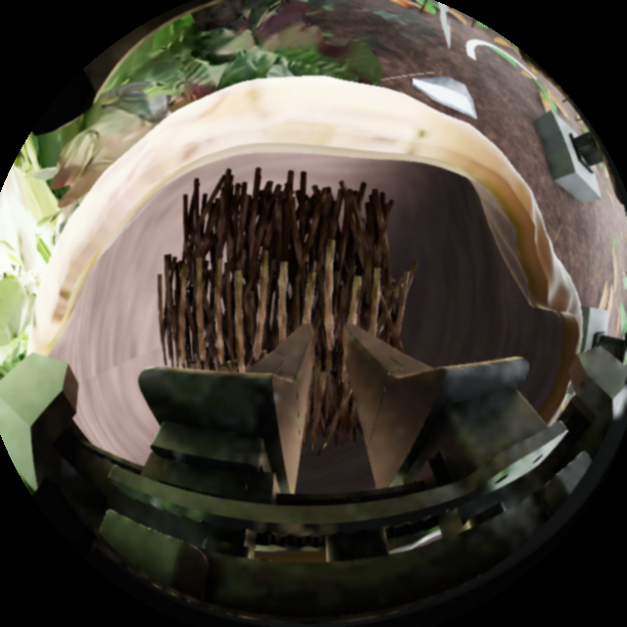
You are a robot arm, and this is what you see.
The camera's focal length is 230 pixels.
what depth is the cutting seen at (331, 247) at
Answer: 0.167 m
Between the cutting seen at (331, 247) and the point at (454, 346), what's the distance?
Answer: 0.155 m
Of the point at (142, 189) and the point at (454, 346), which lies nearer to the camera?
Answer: The point at (142, 189)
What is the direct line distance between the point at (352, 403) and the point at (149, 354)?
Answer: 0.226 m
